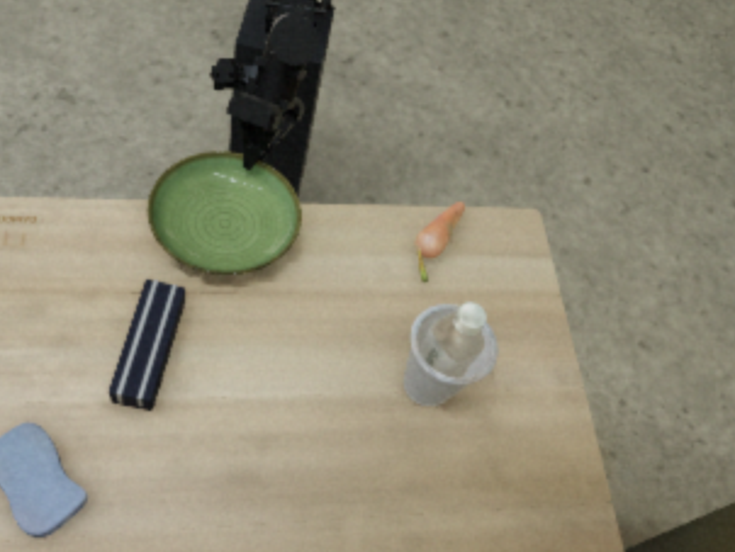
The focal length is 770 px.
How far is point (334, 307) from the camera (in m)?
1.032
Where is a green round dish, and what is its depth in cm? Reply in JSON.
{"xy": [239, 210], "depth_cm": 106.7}
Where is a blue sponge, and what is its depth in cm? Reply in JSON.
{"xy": [10, 468], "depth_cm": 84.3}
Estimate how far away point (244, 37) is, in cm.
123.4
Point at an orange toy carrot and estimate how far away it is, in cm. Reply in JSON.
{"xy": [429, 241], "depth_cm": 106.4}
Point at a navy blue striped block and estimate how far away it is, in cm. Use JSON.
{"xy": [154, 300], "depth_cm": 95.1}
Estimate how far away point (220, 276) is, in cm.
102.2
